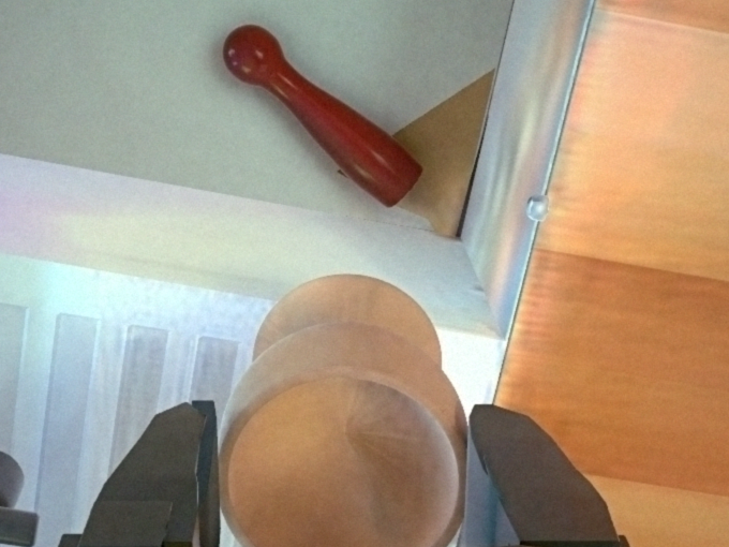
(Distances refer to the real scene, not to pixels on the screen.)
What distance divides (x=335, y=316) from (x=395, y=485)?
0.139 feet

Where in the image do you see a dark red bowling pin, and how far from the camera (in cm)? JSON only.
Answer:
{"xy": [344, 132], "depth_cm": 36.0}

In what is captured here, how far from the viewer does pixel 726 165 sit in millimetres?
292

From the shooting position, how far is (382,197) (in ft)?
1.210

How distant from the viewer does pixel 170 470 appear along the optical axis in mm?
186

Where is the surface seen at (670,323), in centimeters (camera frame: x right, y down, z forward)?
(7.9, 1.3, 30.5)

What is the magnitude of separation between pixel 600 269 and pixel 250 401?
4.87 inches

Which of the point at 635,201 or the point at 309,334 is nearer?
the point at 309,334

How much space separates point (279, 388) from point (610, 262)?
122 mm

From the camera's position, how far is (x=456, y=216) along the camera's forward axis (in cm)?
38.8

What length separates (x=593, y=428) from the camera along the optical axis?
31.3cm

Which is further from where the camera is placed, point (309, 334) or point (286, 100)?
point (286, 100)

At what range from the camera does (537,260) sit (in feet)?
0.976

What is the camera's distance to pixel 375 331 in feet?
0.724

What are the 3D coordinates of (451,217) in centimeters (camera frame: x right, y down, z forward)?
(2.9, -1.9, 38.8)

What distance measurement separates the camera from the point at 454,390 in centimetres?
22.2

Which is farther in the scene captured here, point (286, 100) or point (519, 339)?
point (286, 100)
